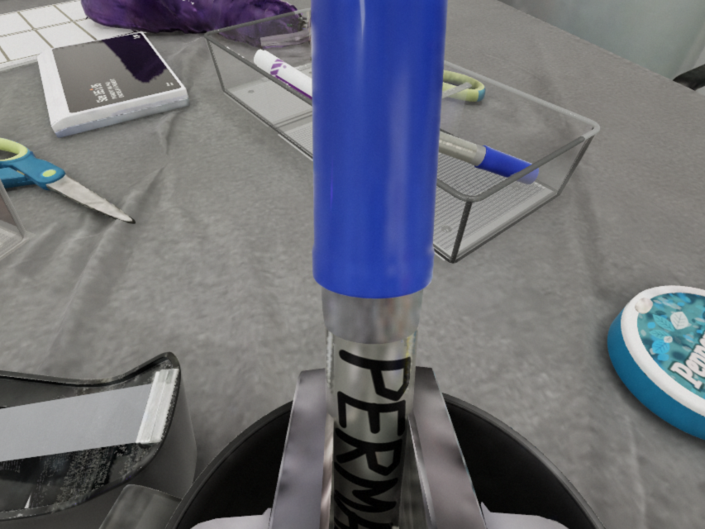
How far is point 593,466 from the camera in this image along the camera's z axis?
0.18 metres

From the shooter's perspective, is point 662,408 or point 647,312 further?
point 647,312

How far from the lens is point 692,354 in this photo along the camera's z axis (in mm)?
199

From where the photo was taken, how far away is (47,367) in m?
0.21

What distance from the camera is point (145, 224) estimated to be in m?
0.29

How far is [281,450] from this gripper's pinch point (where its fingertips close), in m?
0.03

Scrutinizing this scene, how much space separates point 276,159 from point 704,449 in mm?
320

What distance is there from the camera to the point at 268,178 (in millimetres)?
331

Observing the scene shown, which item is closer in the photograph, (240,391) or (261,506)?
(261,506)

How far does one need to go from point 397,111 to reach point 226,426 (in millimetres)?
186

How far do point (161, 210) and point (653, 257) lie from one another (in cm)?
33.4

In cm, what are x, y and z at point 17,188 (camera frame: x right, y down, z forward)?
(-26.1, -6.0, 32.3)

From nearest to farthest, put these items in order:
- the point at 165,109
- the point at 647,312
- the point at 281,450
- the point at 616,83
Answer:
the point at 281,450 → the point at 647,312 → the point at 165,109 → the point at 616,83

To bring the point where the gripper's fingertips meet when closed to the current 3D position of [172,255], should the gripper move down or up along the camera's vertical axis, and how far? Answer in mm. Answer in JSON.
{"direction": "up", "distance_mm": 34}

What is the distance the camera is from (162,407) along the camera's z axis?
0.433ft

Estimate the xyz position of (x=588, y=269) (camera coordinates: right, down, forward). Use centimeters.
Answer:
(14.5, 0.3, 26.2)

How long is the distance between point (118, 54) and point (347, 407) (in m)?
0.54

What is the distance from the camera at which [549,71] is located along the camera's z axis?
471 millimetres

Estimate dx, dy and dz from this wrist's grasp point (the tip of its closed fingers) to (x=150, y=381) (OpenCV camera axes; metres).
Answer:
(-0.074, 0.013, 0.068)

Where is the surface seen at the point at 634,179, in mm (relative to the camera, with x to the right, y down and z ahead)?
(218, -66, 330)

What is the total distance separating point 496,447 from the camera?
93mm

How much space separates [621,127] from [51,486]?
0.47m

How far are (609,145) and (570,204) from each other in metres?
0.11

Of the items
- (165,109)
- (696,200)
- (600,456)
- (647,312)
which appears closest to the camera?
(600,456)

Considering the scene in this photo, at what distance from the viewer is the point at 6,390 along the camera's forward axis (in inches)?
6.19

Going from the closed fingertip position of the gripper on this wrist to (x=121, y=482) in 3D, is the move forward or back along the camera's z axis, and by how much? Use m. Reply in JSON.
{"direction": "forward", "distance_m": 0.042}

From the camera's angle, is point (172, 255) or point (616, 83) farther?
point (616, 83)
